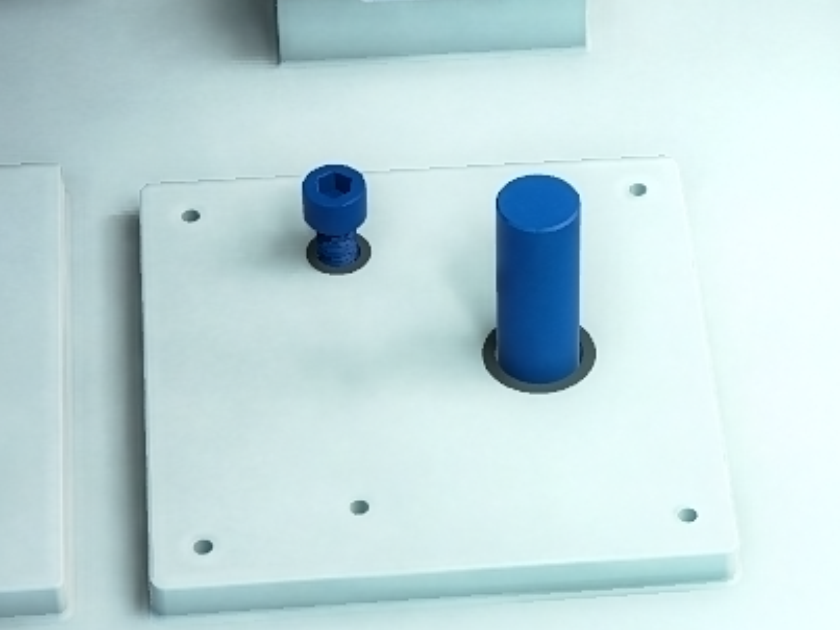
how long the small blue bolt in real life
2.1 cm.

please estimate depth for the smooth blue cylinder located at 542,209
76.3 cm.

Measure the straight-line distance from the smooth blue cylinder located at 542,209 to the small blue bolt located at 336,213.
5.3 cm.

